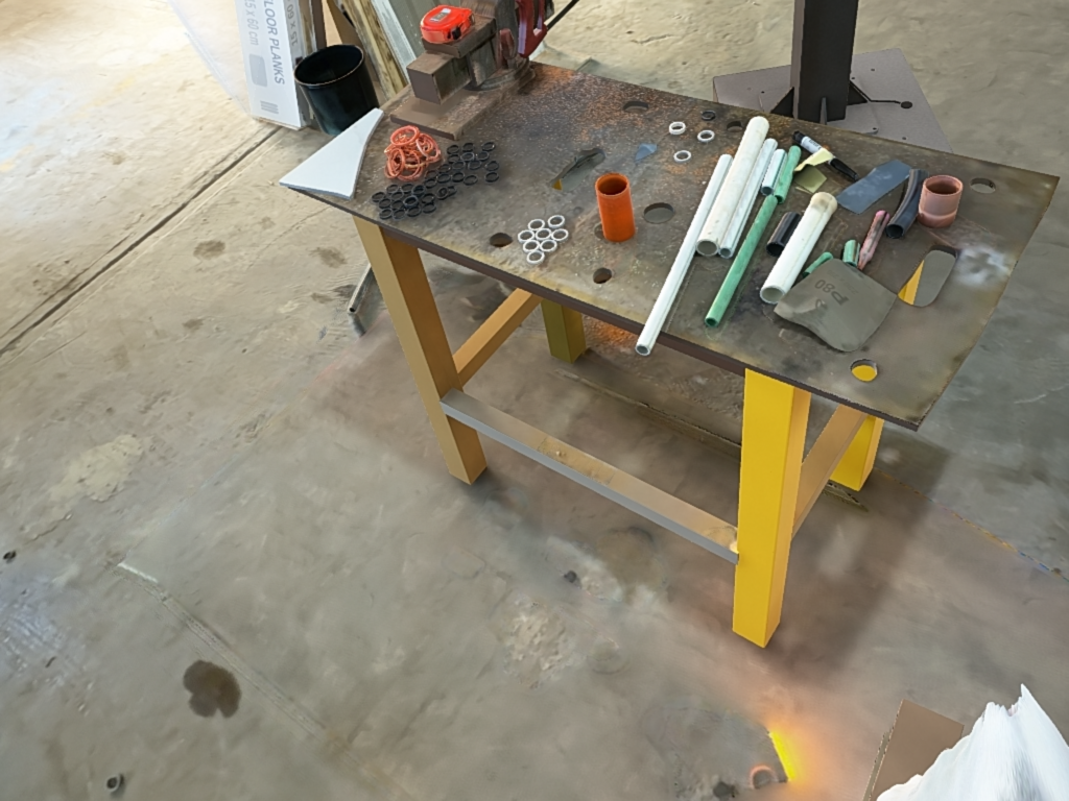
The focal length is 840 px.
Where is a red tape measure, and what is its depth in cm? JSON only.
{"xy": [455, 24], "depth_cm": 149.2}
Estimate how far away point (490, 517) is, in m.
1.967
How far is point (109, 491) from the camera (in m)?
2.255
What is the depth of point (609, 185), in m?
1.257
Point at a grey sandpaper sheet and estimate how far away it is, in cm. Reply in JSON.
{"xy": [838, 302], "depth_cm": 110.4}
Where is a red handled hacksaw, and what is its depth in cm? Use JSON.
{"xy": [525, 35], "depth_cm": 148.8}
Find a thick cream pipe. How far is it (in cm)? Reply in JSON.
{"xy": [712, 234], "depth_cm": 121.0}
